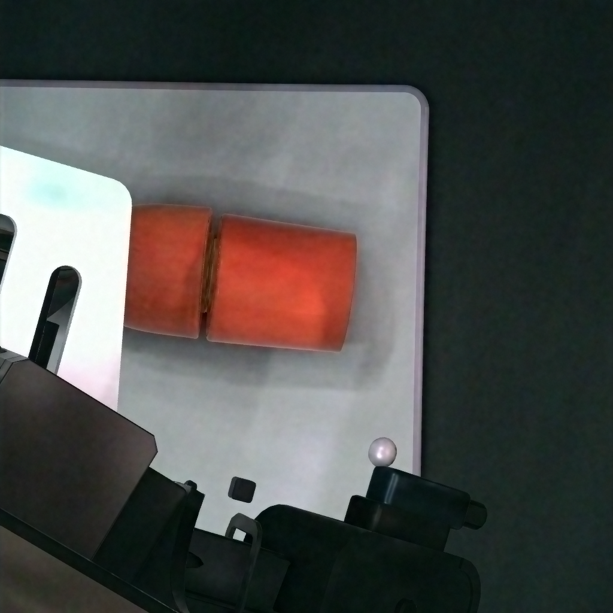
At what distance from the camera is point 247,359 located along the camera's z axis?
687 mm

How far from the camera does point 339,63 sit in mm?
698

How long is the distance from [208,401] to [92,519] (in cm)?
31.5

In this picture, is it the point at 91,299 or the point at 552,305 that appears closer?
the point at 91,299

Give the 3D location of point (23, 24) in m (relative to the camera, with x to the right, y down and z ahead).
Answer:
(-0.088, -0.087, 0.697)

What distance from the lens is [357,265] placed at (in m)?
0.689

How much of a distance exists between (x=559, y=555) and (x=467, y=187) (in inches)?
4.59

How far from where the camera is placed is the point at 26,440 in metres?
0.368

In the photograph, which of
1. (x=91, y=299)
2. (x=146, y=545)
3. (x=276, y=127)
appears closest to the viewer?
(x=146, y=545)

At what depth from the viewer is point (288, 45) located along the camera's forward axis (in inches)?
27.49

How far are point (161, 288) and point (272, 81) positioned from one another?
86 mm

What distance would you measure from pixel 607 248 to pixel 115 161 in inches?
6.06

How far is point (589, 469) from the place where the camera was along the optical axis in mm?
693

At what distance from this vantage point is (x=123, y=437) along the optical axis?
37.2 centimetres

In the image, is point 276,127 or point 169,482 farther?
point 276,127

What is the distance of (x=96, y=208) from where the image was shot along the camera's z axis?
45.2 centimetres

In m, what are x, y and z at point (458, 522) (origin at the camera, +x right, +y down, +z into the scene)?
(0.031, 0.044, 0.461)

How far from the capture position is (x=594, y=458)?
2.276 ft

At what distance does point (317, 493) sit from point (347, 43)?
0.457 feet

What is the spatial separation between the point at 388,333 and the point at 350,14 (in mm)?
100

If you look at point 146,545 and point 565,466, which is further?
point 565,466

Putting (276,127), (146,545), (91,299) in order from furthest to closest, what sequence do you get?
1. (276,127)
2. (91,299)
3. (146,545)

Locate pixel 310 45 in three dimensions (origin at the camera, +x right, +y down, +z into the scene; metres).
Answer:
(0.001, -0.081, 0.698)
